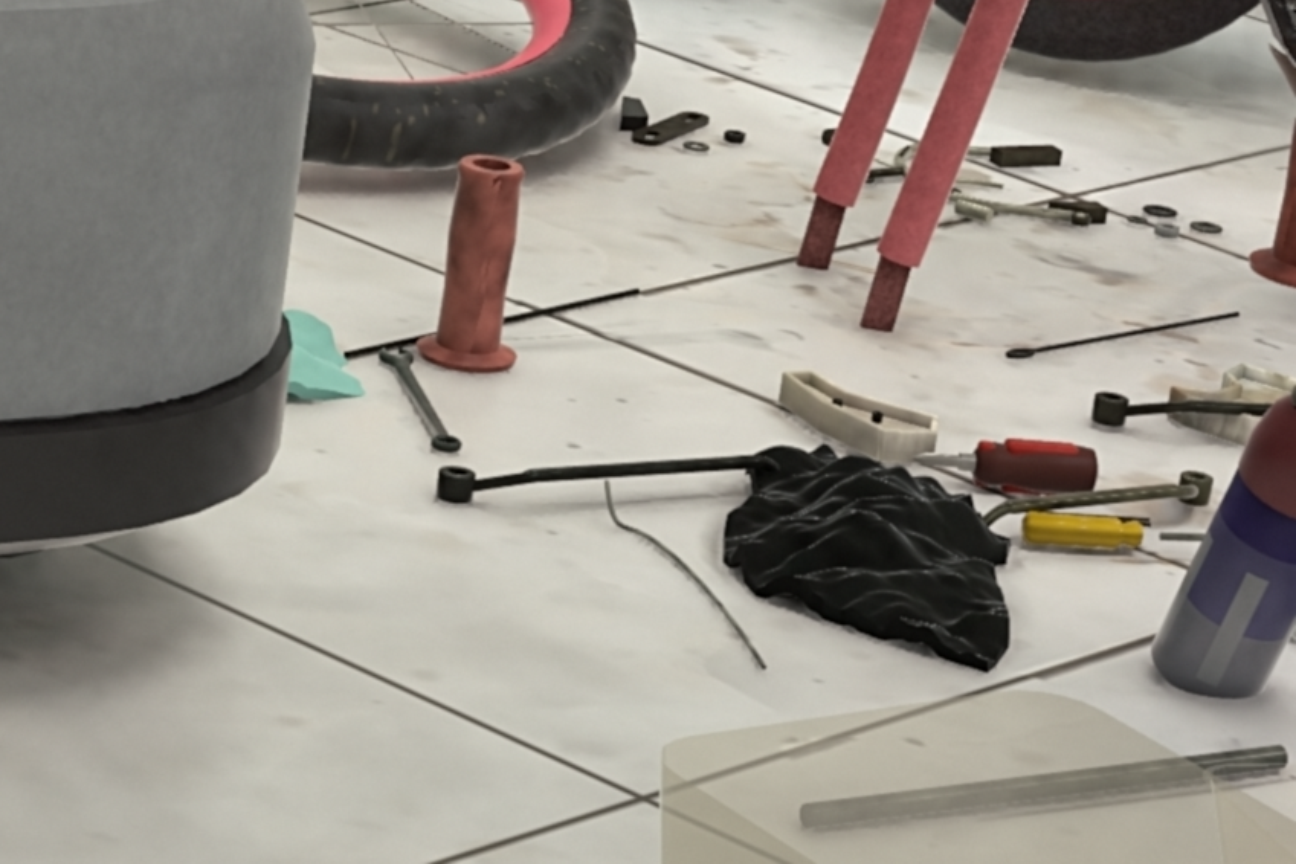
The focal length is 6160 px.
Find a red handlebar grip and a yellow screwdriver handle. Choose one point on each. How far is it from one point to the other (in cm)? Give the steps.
Red handlebar grip: pixel (475, 336), depth ≈ 260.4 cm
Yellow screwdriver handle: pixel (1084, 533), depth ≈ 247.4 cm
Offset in the image plane ≈ 25.2 cm
Depth offset = 260.4 - 247.4 = 13.0 cm
Total distance = √(offset in the image plane² + depth offset²) = √(25.2² + 13.0²) = 28.4 cm
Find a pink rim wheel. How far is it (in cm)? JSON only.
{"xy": [597, 14], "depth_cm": 296.5}
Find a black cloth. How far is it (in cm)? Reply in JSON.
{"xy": [849, 530], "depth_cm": 240.3}
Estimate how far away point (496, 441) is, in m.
2.522
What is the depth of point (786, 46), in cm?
317.6
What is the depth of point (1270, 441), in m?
2.296
